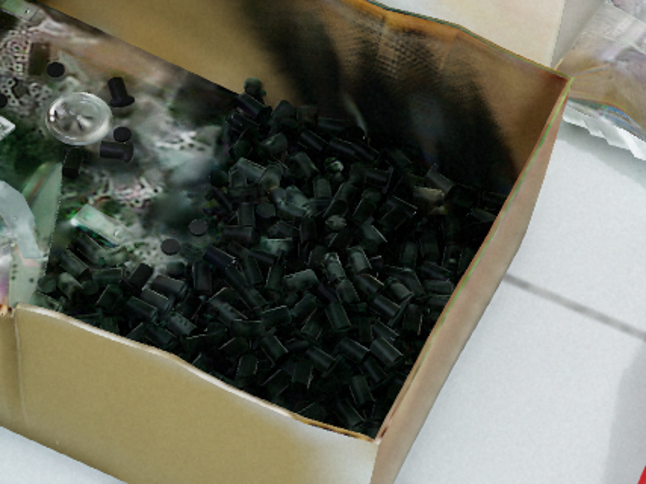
The black peg near (332,210) is how far from the camera?
Answer:
45.4 inches.
Need to know the nearer one: the surface at (242,419) or the surface at (35,194).
Answer:
The surface at (242,419).
Estimate the true distance between the clear round disc near (86,112) and the curved grey-green strip near (15,214).
Answer:
3.1 inches.
If I'm looking through this camera, how far away is the clear round disc near (86,112)?
Answer:
48.1 inches.
What's the depth to the curved grey-green strip near (15,214)?
Answer:
46.1 inches.
Looking at this photo, what's the depth of the surface at (80,248)?
Answer:
45.6 inches.
Estimate the distance from the camera to the surface at (133,2).
Answer:
48.6 inches.
what is distance of the surface at (374,235) to the camera
Answer:
45.3 inches.
